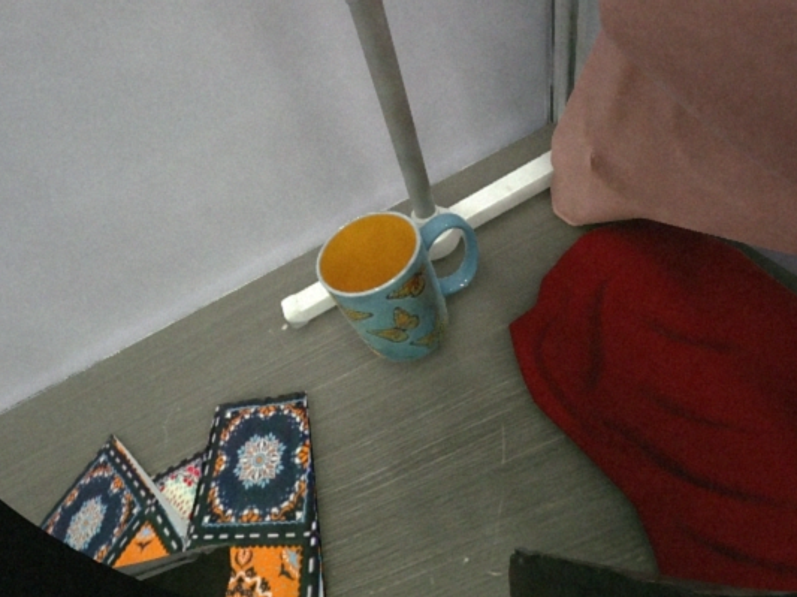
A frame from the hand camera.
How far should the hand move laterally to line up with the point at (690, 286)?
0.241 m to the right.
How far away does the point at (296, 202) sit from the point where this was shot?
Approx. 0.492 m.
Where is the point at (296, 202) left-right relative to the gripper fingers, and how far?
0.068 m to the left.
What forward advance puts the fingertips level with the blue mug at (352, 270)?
Approx. 0.255 m.
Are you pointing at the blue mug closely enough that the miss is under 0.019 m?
Nope.
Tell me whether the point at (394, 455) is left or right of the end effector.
Right.
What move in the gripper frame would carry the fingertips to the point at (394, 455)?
0.034 m to the right; 0.105 m down; 0.178 m forward.
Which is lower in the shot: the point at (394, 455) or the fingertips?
The fingertips.
